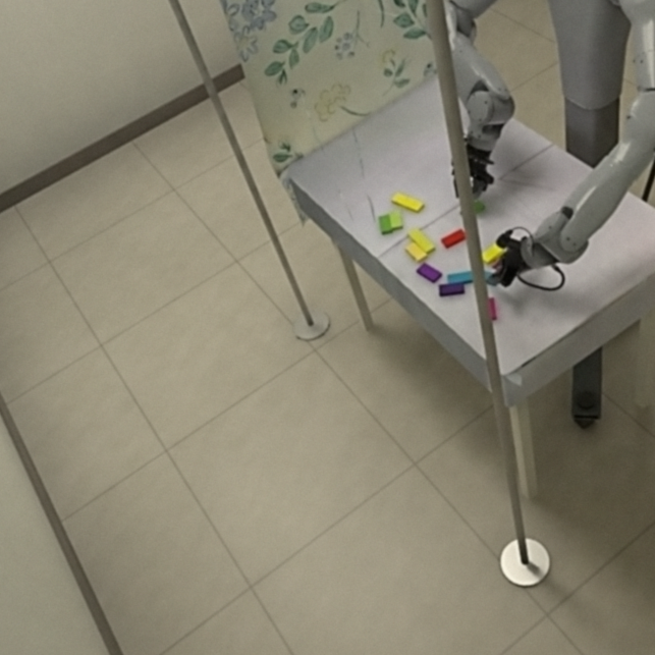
What's the camera depth reading for the point at (x=321, y=536)? Reply in plain English. Seen from the camera, the point at (x=321, y=536) lies at a depth of 2.49 m.
What's the camera depth reading for the point at (x=613, y=339)? Reply in plain English. Seen from the camera, the point at (x=613, y=339) lies at a depth of 2.64 m.
What's the camera depth reading for the point at (x=636, y=596)? Reply in plain English. Seen from the camera, the point at (x=636, y=596) lies at a depth of 2.14 m.
What's the camera depth reading for the point at (x=382, y=399)? Reply in plain English. Seen from the camera, the point at (x=382, y=399) lies at a depth of 2.73 m.
What's the camera depth reading for the point at (x=156, y=383)? Reply in plain English. Seen from the camera, the point at (x=156, y=383) lies at a depth of 3.02 m.
What's the camera depth reading for the point at (x=536, y=101)? Reply in plain English. Seen from the camera, the point at (x=536, y=101) lies at a depth of 3.48 m.
From this vantage point, how far off is the point at (x=534, y=170)? Reply in plain English. From the viewpoint of this photo, the point at (x=534, y=170) is 2.16 m away.
Taking depth into account, what's the distance between the point at (x=536, y=101) and the point at (x=534, y=170)? Reply in plain English. The Euclidean distance from the point at (x=536, y=101) to the point at (x=534, y=170) measures 1.48 m.
